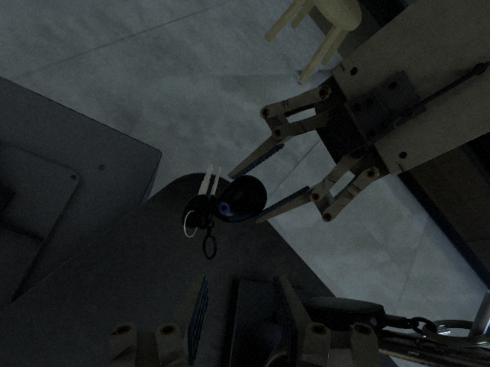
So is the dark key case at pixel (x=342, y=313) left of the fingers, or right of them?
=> That's right.
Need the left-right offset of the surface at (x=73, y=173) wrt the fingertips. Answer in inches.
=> That's 11.7 inches left.
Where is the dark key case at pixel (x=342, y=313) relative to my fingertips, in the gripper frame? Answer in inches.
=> You'd move 3.4 inches right, 1.7 inches down and 1.3 inches forward.
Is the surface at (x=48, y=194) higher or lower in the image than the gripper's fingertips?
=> In the image, the surface at (x=48, y=194) appears higher than the gripper's fingertips.
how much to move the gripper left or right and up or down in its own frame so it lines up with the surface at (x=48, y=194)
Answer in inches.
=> To center the surface at (x=48, y=194) on the tool axis, the gripper moves 12.7 inches left and 1.3 inches up.
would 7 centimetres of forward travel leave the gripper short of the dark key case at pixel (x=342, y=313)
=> No.
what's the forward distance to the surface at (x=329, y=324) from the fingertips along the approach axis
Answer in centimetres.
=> Approx. 4.1 centimetres.
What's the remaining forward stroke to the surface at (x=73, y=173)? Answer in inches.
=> Roughly 11.3 inches ahead of the tips.
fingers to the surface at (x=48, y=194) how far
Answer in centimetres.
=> 41.2 centimetres in a straight line.
